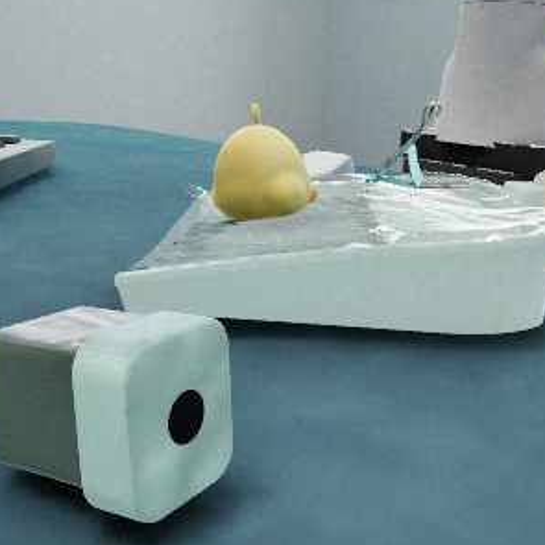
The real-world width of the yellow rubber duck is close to 3 cm.
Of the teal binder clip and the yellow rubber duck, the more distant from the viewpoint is the teal binder clip.
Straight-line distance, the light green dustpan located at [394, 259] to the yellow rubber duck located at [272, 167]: 7 cm.
